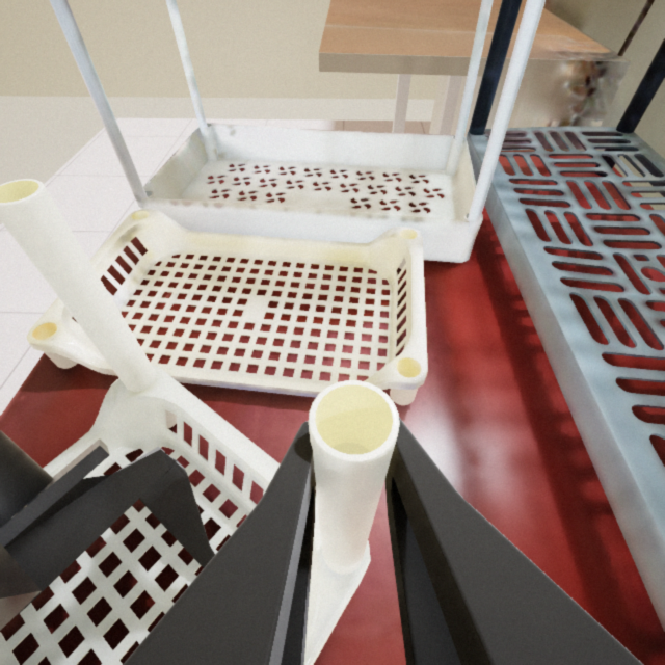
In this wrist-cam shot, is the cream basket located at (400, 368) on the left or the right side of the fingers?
right
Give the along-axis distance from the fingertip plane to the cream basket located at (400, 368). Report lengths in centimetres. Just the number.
14.8
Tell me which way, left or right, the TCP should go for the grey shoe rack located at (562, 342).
right
